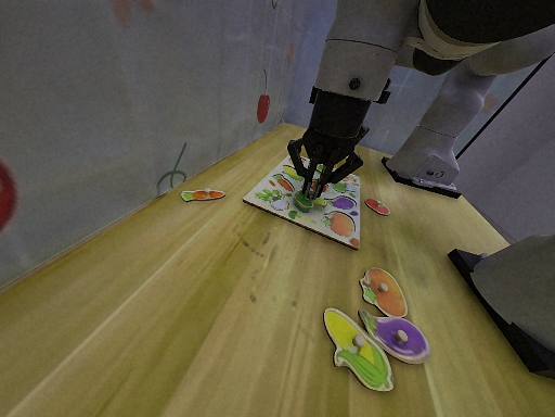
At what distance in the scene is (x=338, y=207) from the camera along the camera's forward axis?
0.38 m

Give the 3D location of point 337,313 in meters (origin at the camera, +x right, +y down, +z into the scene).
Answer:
(0.072, 0.124, 0.208)

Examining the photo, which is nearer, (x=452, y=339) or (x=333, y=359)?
(x=333, y=359)

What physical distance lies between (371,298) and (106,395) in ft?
0.90

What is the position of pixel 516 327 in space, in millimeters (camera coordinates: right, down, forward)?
(306, 152, 223)

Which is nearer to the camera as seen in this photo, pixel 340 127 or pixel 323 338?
pixel 323 338

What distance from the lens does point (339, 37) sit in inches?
7.39

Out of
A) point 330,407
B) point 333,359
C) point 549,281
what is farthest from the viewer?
point 549,281

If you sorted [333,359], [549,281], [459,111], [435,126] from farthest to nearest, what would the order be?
[435,126]
[459,111]
[549,281]
[333,359]

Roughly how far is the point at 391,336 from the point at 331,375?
0.09m

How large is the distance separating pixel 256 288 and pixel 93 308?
0.16 m

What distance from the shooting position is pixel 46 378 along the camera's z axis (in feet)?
0.43

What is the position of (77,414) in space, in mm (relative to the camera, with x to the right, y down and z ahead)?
(-140, 144, 122)

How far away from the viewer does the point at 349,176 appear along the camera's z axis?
504mm

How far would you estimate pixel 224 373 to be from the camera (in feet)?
0.50

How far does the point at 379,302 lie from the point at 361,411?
112 millimetres

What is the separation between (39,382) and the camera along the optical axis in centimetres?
12.9

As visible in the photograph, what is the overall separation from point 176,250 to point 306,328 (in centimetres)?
18.7

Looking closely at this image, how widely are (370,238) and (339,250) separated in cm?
8.2

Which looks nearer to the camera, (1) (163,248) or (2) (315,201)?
(1) (163,248)

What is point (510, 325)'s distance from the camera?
9.04 inches

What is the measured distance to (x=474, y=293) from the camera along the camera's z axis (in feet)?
0.91

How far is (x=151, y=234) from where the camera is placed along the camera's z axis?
24.1 cm
